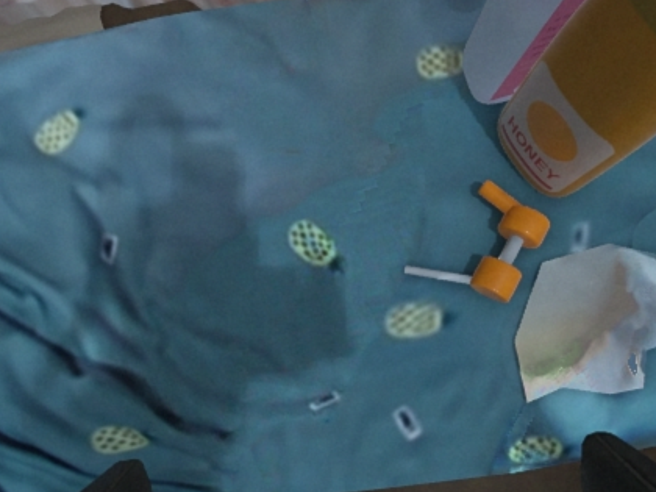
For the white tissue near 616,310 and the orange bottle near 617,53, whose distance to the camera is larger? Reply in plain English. The white tissue is further.
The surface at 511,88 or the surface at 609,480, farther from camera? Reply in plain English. The surface at 511,88 is further.
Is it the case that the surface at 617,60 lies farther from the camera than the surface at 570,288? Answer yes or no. No.
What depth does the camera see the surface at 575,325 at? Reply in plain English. 32.6 centimetres.
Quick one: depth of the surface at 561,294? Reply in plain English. It's roughly 33.2 centimetres from the lens.
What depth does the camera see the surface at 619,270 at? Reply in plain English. The camera is 33.1 centimetres from the surface at 619,270.
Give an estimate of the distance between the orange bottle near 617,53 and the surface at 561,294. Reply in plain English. About 17.9 centimetres apart.
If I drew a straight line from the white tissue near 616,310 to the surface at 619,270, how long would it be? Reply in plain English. Somewhere around 2.9 centimetres.
